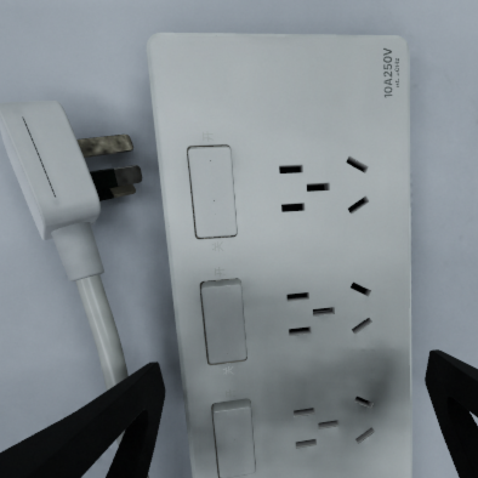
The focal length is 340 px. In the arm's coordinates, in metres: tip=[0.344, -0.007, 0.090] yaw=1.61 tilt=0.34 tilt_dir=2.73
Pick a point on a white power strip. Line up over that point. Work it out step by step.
White power strip: pixel (297, 334)
Where the gripper would land: (289, 359)
Offset right in the image ≈ 0.004 m
Offset up in the image ≈ 0.009 m
Image right, in the arm's axes = (cos(yaw), sin(yaw)) = (cos(1.61), sin(1.61)) = (-0.039, 0.999)
Image up, in the arm's axes = (-sin(yaw), cos(yaw)) = (-0.999, -0.039)
Move = offset right · image right + offset up · image up = 0.004 · (-0.039, 0.999) + 0.009 · (-0.999, -0.039) = (-0.009, 0.004) m
Goal = tip + move = (0.344, -0.007) + (-0.009, 0.004) = (0.335, -0.003) m
Length of the move = √((-0.009)² + 0.004²) = 0.010 m
Lined up before moving (within 0.02 m)? 0.010 < 0.02, so yes
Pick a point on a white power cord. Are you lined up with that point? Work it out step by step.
White power cord: pixel (49, 152)
Where the gripper would land: (289, 359)
Offset right in the image ≈ -0.067 m
Offset up in the image ≈ 0.073 m
Image right, in the arm's axes = (cos(yaw), sin(yaw)) = (cos(1.61), sin(1.61)) = (-0.039, 0.999)
Image up, in the arm's axes = (-sin(yaw), cos(yaw)) = (-0.999, -0.039)
Move = offset right · image right + offset up · image up = -0.067 · (-0.039, 0.999) + 0.073 · (-0.999, -0.039) = (-0.070, -0.070) m
Goal = tip + move = (0.344, -0.007) + (-0.070, -0.070) = (0.274, -0.077) m
Length of the move = √((-0.070)² + (-0.070)²) = 0.099 m
Lined up (within 0.02 m)? 0.099 ≥ 0.02, so no
